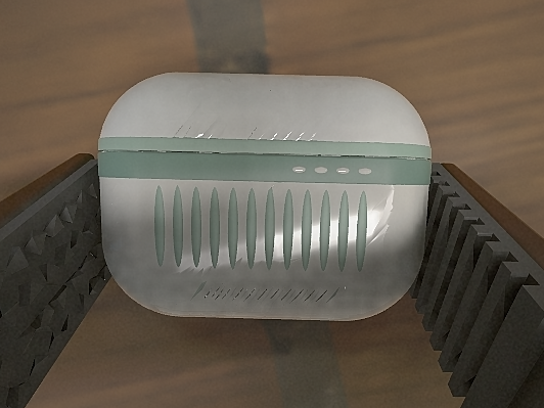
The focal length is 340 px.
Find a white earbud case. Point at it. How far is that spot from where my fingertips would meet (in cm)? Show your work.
Where the fingertips would meet: pixel (266, 211), depth: about 7.2 cm
White earbud case: pixel (343, 184), depth: about 5.5 cm
Ahead = object depth - fingertip depth = 5.5 - 7.2 = -1.7 cm
Right of the fingertips: about 1.3 cm
Down from the fingertips: about -0.4 cm
Total distance = sqrt(ahead^2 + right^2 + down^2) = sqrt((-1.7)^2 + 1.3^2 + (-0.4)^2) = 2.2 cm
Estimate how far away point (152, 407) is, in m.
0.104
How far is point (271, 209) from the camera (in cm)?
5.5
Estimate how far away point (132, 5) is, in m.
0.091
